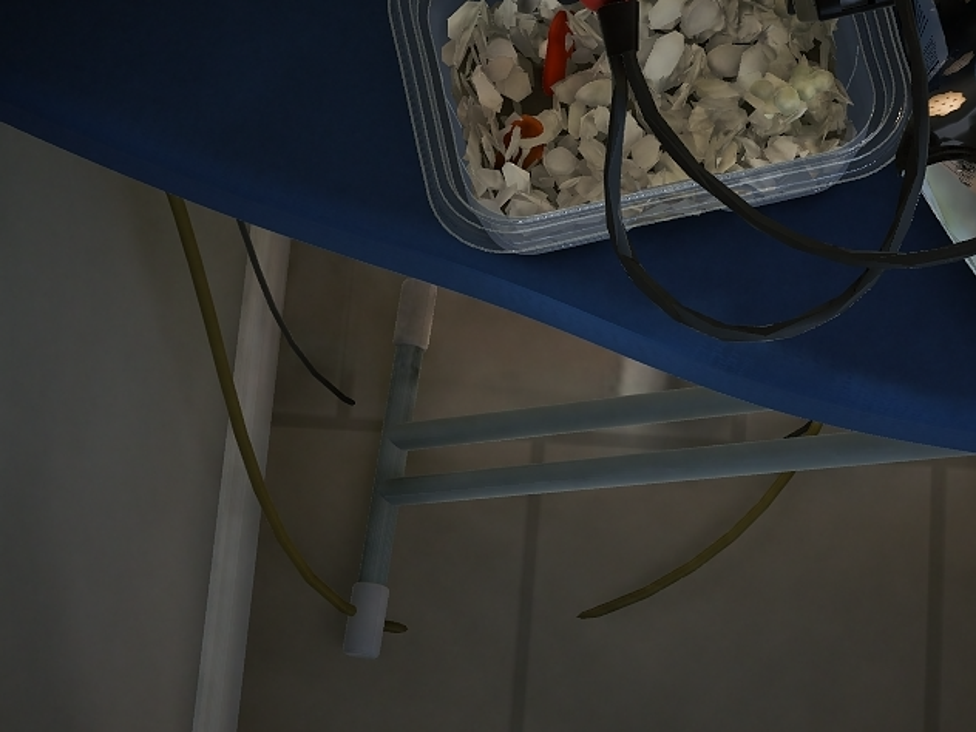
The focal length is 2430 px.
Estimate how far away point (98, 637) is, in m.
1.482
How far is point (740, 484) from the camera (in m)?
1.877
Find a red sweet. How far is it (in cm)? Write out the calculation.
Position in the image: (558, 51)
Edges: (555, 83), (564, 11)
Size in the image = √((564 − 555)² + (83 − 11)²) = 73 px
Real size ≈ 2.9 cm
Depth = focal length × real size / size in the image = 2430 × 2.9 / 73 = 96.5 cm
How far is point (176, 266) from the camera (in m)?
1.633
